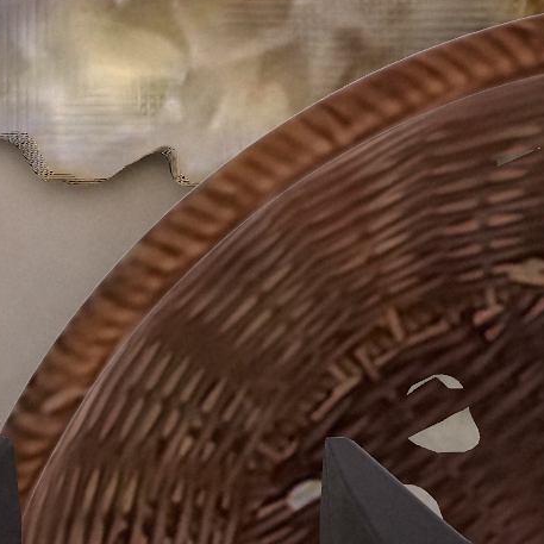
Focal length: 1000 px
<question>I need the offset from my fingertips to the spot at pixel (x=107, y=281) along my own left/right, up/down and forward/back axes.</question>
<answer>Left by 0.010m / up by 0.009m / forward by 0.033m</answer>
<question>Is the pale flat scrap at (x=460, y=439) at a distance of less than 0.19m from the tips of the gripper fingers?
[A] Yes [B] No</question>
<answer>A</answer>
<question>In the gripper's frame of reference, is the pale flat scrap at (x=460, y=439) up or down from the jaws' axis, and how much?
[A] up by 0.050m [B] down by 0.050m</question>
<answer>B</answer>
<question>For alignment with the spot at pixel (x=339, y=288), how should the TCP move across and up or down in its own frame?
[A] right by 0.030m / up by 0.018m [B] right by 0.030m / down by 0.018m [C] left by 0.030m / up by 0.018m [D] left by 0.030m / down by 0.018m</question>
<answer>B</answer>
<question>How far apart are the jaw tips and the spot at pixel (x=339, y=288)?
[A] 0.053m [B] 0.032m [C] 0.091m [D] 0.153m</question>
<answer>C</answer>
